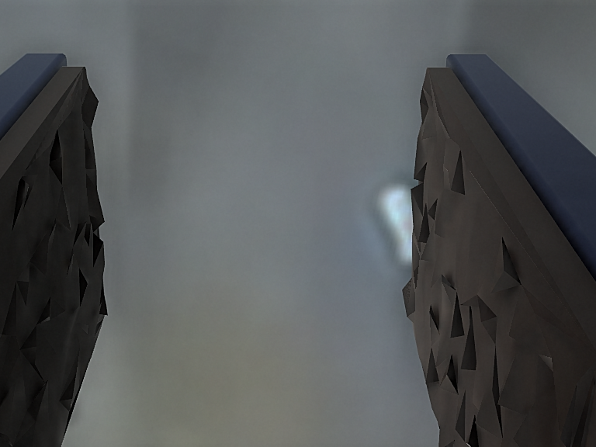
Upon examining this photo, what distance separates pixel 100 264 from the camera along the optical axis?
8.9 cm

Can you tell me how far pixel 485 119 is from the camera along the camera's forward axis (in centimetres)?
7.0

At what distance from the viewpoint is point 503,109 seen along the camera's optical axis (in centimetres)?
7.0

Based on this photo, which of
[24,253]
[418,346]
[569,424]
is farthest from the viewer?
[418,346]

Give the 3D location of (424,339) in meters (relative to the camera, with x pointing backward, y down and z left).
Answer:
(-0.083, 0.010, -0.011)

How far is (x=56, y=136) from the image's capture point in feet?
0.234

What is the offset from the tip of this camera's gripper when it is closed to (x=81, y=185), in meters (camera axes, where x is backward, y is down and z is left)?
(0.009, -0.001, 0.014)

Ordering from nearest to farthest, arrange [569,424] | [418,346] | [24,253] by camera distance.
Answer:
[569,424] < [24,253] < [418,346]

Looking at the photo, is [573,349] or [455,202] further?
[455,202]

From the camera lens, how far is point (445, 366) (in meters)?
0.074

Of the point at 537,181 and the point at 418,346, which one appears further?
the point at 418,346

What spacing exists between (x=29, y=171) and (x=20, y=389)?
1.5 centimetres

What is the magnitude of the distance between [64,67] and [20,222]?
0.025 meters

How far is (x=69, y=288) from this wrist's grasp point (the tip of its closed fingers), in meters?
0.021

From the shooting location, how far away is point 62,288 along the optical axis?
0.071 metres

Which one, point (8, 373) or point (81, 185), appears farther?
point (81, 185)

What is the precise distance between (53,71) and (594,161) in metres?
0.045

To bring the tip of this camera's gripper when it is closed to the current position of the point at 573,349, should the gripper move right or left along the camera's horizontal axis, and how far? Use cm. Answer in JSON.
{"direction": "right", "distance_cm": 1.6}

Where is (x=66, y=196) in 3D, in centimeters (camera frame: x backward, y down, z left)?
(-7.4, -0.2, 1.8)

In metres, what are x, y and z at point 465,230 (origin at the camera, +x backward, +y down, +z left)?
(-0.065, 0.001, -0.011)

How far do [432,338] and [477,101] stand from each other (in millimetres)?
19

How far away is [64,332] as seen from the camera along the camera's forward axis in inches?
2.90

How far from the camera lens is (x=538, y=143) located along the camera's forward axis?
0.063m

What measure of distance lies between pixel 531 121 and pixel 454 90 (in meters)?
0.011

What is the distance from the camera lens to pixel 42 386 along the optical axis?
0.067 metres
